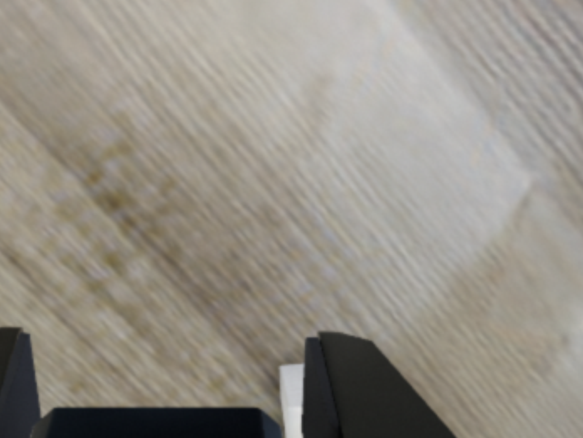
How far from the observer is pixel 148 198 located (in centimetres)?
30.6

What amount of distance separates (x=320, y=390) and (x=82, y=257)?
184mm

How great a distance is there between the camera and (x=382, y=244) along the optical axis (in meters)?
0.323

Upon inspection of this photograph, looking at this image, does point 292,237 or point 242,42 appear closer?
point 242,42

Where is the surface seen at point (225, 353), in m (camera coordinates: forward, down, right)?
(0.332, 0.051, -0.026)

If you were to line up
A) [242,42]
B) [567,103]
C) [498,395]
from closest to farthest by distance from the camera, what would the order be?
[242,42]
[567,103]
[498,395]

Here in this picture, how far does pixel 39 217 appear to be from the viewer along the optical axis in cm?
30.4

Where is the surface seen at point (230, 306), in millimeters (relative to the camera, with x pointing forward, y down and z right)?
(325, 33, -23)

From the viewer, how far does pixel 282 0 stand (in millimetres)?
287

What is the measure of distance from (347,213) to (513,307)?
0.246 feet

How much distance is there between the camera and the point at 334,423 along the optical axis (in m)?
0.137

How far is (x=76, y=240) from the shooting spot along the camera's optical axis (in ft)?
1.013

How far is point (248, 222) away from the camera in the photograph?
12.36 inches

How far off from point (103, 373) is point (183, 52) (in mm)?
127

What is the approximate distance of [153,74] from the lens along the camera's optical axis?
0.954 feet

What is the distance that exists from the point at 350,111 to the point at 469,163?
0.047 m

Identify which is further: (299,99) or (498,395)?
(498,395)

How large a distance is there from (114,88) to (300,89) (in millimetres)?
64

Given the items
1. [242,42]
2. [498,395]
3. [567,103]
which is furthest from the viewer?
[498,395]

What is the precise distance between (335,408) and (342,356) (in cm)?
1.8

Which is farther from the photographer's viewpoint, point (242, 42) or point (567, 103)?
point (567, 103)

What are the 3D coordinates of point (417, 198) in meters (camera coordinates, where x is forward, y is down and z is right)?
(0.318, -0.007, 0.045)

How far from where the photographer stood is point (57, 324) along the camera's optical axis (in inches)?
12.58
